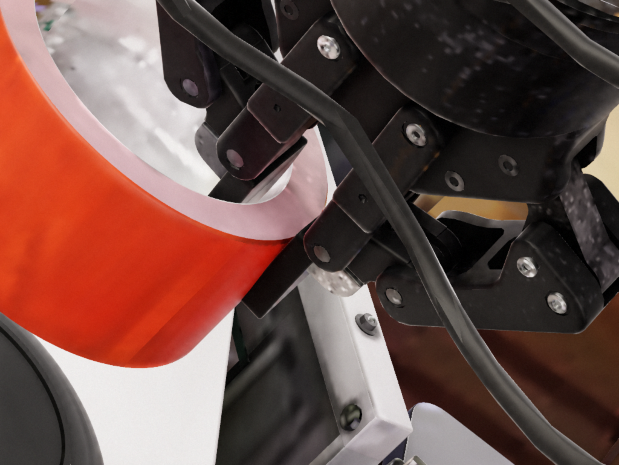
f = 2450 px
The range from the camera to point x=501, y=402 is 0.431 metres.
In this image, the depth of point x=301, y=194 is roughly 0.583 metres.
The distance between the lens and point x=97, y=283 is 0.551 metres.
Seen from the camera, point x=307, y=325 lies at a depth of 1.137 metres.
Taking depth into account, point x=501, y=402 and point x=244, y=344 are 0.743 metres apart.
